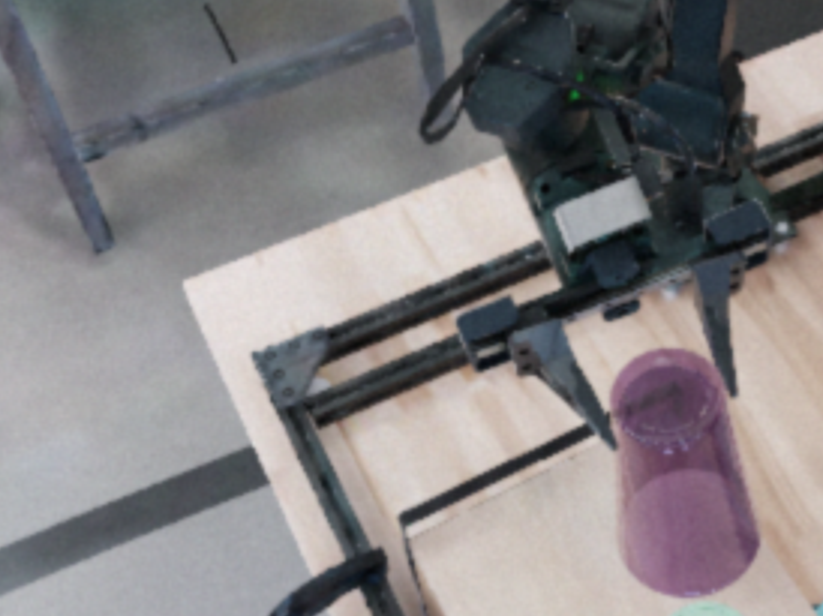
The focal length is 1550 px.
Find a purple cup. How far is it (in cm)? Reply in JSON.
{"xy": [674, 521], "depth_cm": 86.6}
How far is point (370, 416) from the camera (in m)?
1.212
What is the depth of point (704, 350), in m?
1.245
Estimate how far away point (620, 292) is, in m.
0.854
